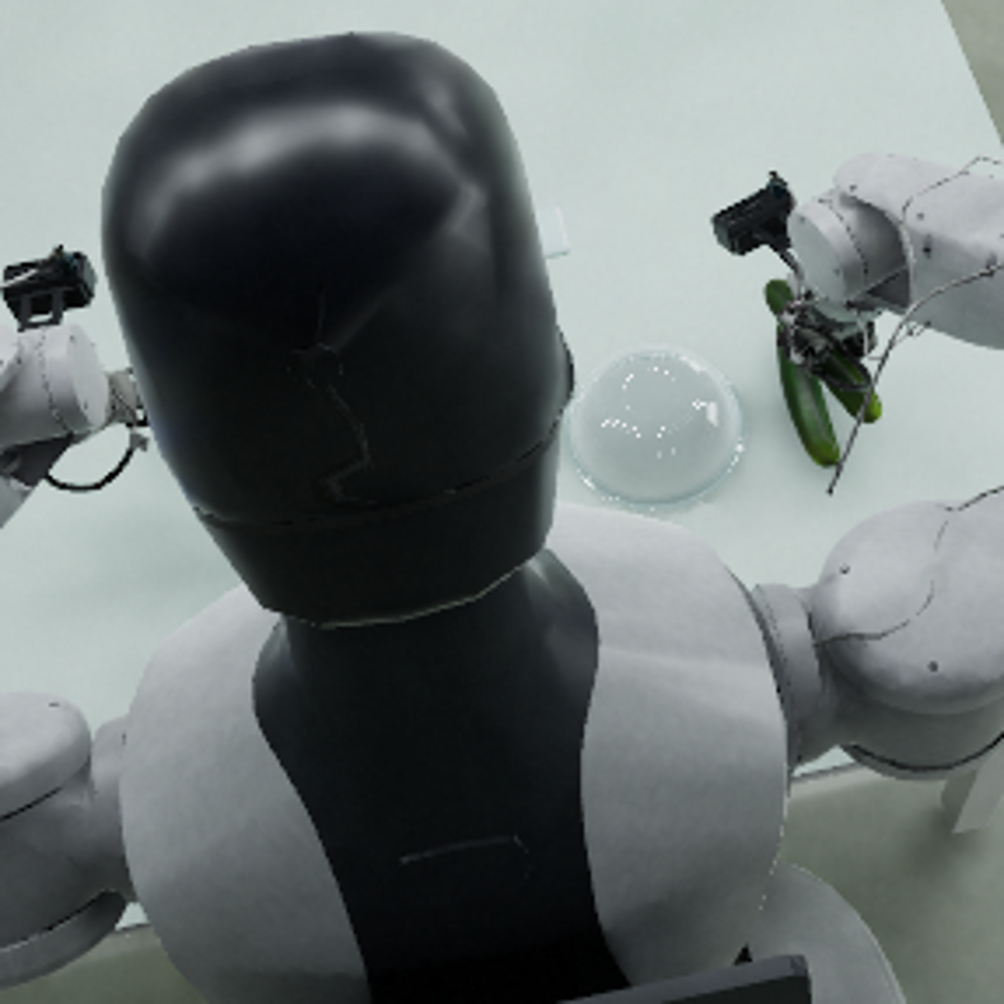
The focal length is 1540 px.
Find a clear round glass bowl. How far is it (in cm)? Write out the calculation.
Location: (673, 411)
Opposite edges: (594, 489), (716, 367)
Size in pixels = sqrt((716 - 594)^2 + (489 - 367)^2) = 173 px
Physical size: about 15.6 cm
Depth = focal length * physical size / size in pixels = 1540 * 15.6 / 173 = 138.9 cm
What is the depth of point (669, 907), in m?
0.695
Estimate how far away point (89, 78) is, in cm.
170.3
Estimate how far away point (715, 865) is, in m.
0.700
